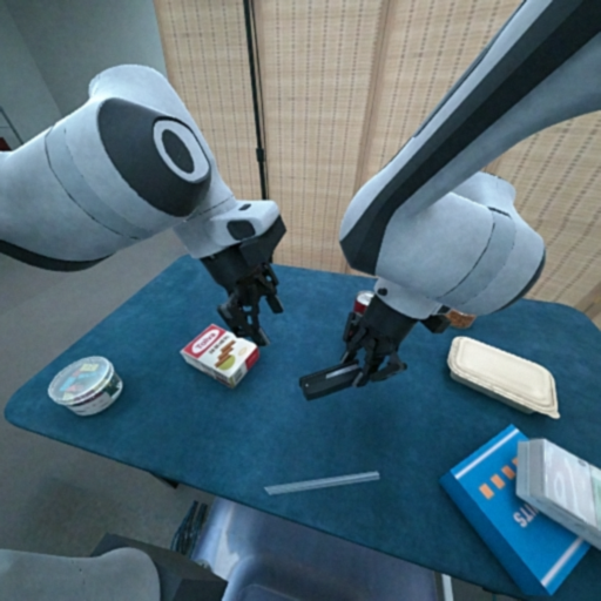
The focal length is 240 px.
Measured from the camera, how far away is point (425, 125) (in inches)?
5.71

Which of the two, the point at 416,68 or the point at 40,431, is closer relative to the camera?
the point at 40,431

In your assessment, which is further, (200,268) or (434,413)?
(200,268)

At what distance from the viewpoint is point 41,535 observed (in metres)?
0.89

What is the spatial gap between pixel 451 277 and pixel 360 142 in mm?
1162

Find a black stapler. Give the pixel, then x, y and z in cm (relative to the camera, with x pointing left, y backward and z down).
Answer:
(329, 383), at (-5.0, -41.7, 14.4)

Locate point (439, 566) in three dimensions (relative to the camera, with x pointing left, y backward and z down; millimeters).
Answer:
(-195, -335, 373)

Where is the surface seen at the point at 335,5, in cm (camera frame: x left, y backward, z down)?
(-12.6, -87.2, -107.8)

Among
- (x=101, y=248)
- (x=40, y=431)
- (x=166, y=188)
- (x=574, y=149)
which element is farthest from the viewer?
(x=574, y=149)

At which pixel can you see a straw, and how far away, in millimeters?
(351, 478), 403 millimeters

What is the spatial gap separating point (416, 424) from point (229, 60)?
148.9 centimetres

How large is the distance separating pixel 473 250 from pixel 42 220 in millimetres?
335

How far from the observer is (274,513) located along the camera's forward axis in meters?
0.38

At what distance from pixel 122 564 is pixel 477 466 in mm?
515

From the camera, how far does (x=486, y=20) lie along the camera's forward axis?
75.1cm

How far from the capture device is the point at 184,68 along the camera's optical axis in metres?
1.06

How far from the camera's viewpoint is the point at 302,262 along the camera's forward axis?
1.60m

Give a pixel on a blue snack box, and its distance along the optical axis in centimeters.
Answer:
(512, 528), 32.5 centimeters

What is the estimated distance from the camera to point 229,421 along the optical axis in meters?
0.48

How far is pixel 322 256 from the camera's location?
60.46 inches
